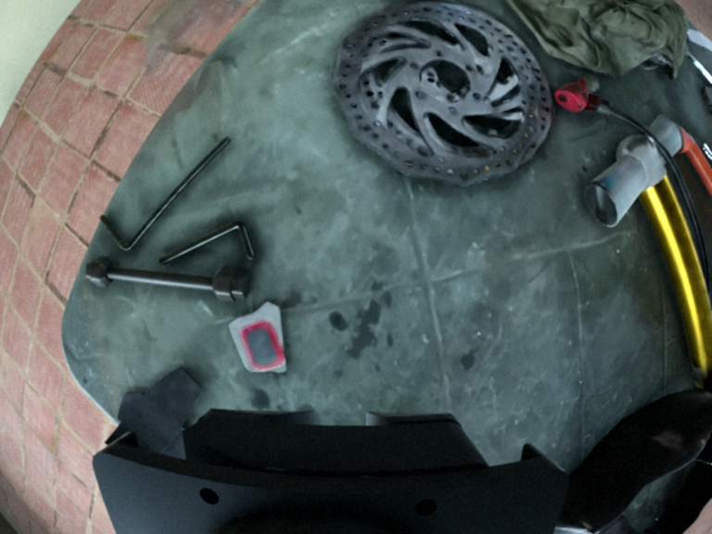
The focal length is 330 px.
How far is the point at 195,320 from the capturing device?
201 millimetres

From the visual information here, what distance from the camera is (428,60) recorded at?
7.84 inches

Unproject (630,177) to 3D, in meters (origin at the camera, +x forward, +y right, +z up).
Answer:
(0.178, 0.201, 0.066)

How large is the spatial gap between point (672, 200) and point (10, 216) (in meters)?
2.038

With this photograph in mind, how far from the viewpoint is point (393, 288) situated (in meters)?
0.206

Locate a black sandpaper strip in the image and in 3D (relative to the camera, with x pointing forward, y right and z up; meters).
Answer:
[169, 398], at (0.195, -0.131, -0.092)

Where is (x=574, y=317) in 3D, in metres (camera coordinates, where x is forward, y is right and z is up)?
(0.208, 0.162, -0.038)

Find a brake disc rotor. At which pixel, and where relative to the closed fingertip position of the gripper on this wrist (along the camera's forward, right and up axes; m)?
(393, 5), offset (0.054, 0.037, 0.281)

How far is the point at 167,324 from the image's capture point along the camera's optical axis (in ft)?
0.657

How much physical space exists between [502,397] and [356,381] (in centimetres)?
10.4

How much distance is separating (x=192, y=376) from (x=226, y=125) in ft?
0.571

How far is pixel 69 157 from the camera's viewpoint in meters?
0.929

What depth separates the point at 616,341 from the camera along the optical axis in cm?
20.8

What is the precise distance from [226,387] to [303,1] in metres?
0.296

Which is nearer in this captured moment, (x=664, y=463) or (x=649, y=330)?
(x=664, y=463)

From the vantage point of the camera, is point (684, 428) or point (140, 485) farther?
point (684, 428)

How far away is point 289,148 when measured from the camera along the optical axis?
0.204 m

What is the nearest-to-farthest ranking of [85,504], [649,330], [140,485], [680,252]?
[140,485] → [680,252] → [649,330] → [85,504]

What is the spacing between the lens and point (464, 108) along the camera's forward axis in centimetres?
20.0
